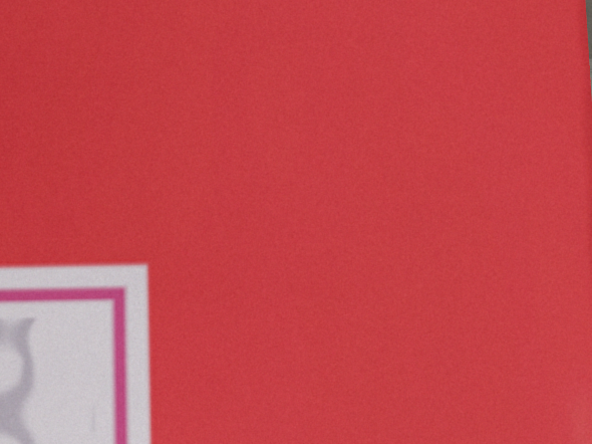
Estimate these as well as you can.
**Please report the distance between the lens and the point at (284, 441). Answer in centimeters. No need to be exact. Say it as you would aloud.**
eleven centimetres

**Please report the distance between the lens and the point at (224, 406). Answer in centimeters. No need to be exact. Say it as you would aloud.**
eleven centimetres

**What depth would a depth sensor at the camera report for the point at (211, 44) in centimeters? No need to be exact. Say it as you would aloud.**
twelve centimetres

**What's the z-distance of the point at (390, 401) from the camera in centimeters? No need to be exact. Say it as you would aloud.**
eleven centimetres

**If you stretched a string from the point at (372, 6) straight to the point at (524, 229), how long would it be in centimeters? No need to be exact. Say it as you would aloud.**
two centimetres

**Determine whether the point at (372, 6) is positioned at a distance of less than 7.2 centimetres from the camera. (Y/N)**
N

